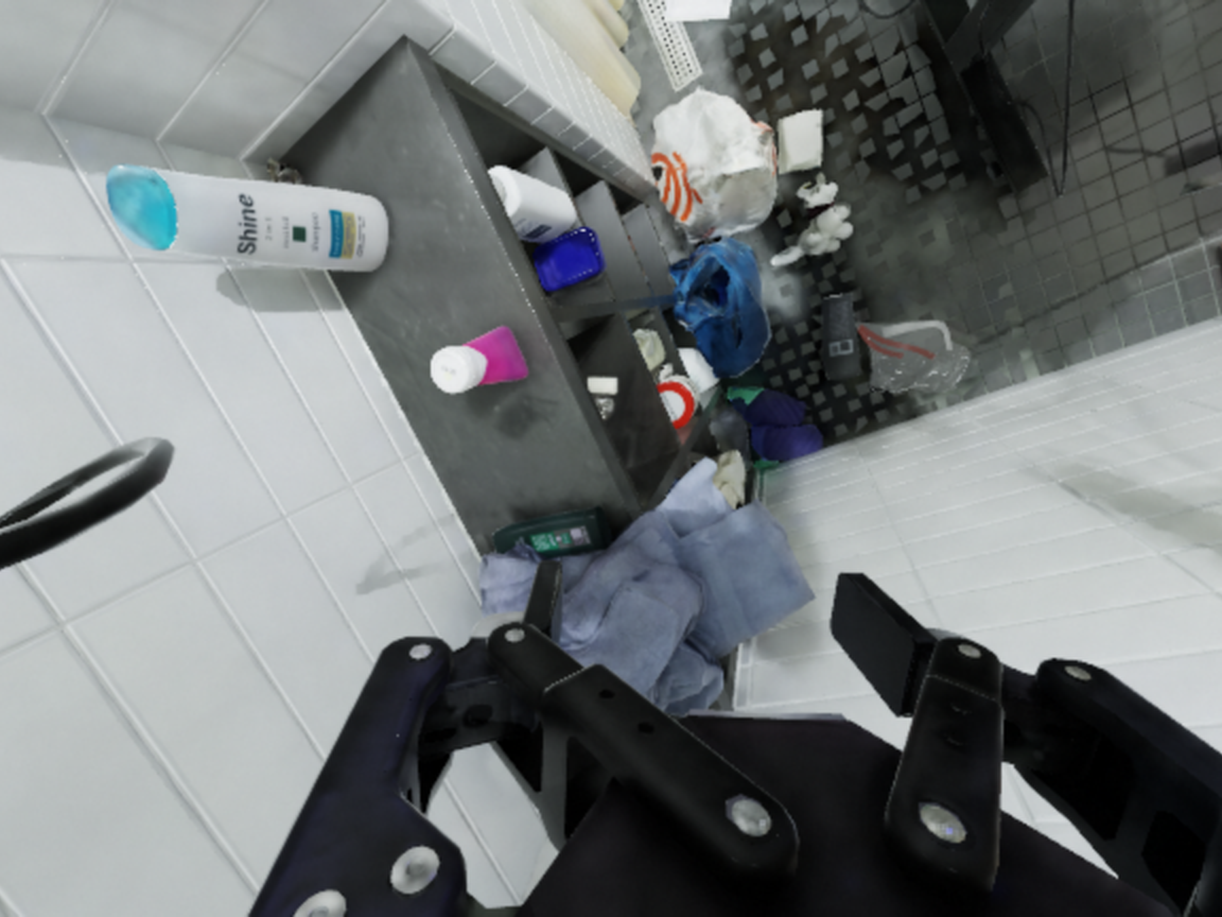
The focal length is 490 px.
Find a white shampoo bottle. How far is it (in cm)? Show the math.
Location: (211, 226)
Edges: (241, 261), (250, 180)
Size in pixels = √((250 - 241)² + (261 - 180)²) = 81 px
Actual size ≈ 6.2 cm
Distance = focal length · actual size / size in pixels = 490 · 6.2 / 81 = 37.5 cm
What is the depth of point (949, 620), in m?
0.586
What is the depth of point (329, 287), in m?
0.545
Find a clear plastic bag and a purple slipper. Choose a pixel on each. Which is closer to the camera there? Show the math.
Clear plastic bag: at (911, 344), depth ≈ 108.9 cm
Purple slipper: at (805, 434), depth ≈ 129.2 cm
Compare the depths: 108.9 < 129.2
Closer to the camera: clear plastic bag
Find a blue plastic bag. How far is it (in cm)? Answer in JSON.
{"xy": [722, 330], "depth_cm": 113.0}
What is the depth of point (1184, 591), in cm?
48.8
